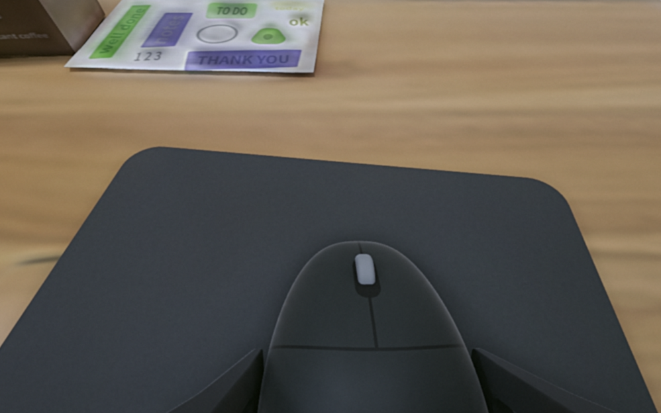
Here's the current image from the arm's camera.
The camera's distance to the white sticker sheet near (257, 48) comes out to 253 millimetres.
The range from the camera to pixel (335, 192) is 171 millimetres.
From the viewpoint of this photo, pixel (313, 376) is 80 millimetres away.
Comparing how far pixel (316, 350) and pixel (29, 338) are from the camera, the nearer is pixel (316, 350).
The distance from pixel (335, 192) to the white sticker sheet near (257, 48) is 163 millimetres.
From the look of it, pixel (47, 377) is 117 millimetres from the camera.
